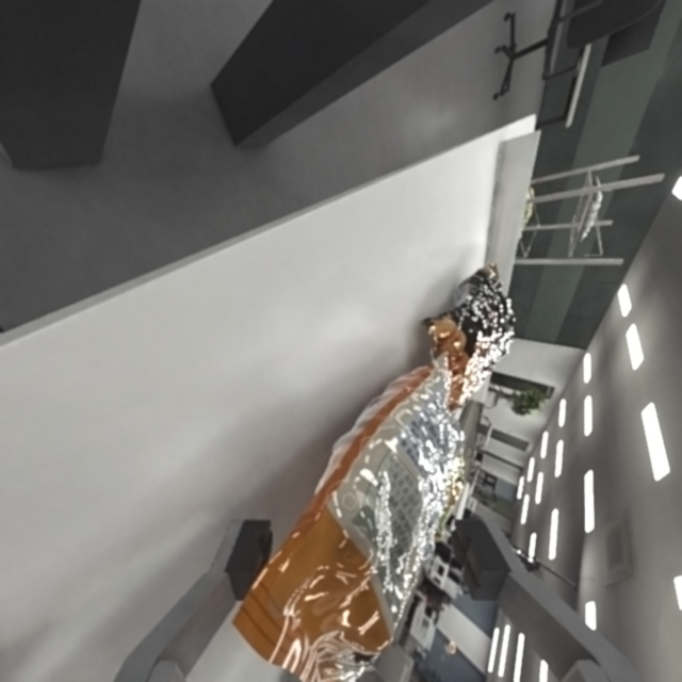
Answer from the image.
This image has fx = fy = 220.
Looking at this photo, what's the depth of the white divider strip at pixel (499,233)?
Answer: Approx. 38.2 cm
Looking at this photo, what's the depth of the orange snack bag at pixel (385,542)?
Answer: Approx. 8.8 cm
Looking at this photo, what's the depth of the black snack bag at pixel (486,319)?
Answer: Approx. 23.9 cm
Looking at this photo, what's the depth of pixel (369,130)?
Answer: Approx. 115.0 cm
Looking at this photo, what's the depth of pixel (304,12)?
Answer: Approx. 41.3 cm
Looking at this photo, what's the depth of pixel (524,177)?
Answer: Approx. 32.5 cm
